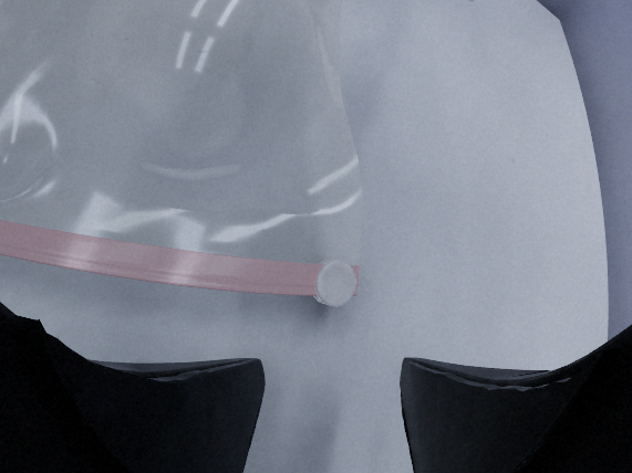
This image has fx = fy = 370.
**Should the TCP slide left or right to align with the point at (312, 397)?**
Left.

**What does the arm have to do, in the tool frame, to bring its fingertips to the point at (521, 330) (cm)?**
Right by 11.6 centimeters, down by 7.2 centimeters, forward by 8.2 centimeters.

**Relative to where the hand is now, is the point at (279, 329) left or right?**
Left.

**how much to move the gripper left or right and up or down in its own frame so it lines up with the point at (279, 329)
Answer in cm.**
Left by 2.4 centimeters, down by 2.7 centimeters.

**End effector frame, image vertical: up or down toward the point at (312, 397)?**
Down.

